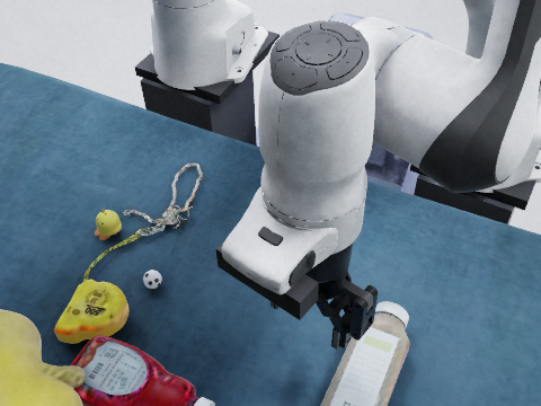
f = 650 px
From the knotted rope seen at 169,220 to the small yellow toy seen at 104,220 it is 3 in.
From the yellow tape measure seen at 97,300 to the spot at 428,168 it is 17 in.
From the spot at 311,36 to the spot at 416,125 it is 4 in.
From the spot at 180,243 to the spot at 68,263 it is 6 in.
